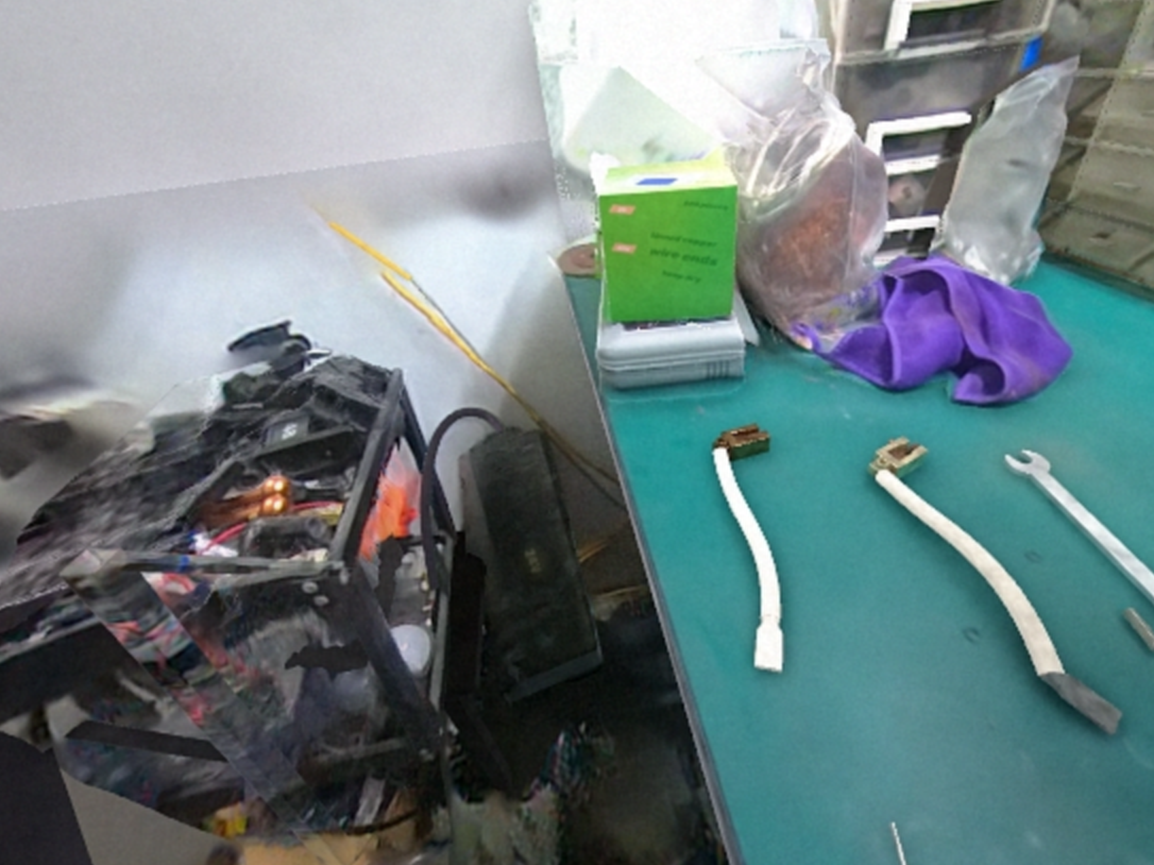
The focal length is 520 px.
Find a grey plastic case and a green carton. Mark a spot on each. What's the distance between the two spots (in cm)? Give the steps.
Grey plastic case: pixel (628, 370), depth ≈ 39.8 cm
Green carton: pixel (683, 273), depth ≈ 40.1 cm
Gap in the image plane ≈ 8.6 cm
Depth gap = 40.1 - 39.8 = 0.3 cm
Total distance = sqrt(gap in the image plane^2 + depth gap^2) = sqrt(8.6^2 + 0.3^2) = 8.6 cm
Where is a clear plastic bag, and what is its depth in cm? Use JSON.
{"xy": [1012, 200], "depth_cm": 48.0}
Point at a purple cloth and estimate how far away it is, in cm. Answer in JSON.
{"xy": [1016, 358], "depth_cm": 38.3}
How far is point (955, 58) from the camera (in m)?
0.455
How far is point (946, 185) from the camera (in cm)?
51.7
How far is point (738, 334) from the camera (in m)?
0.396
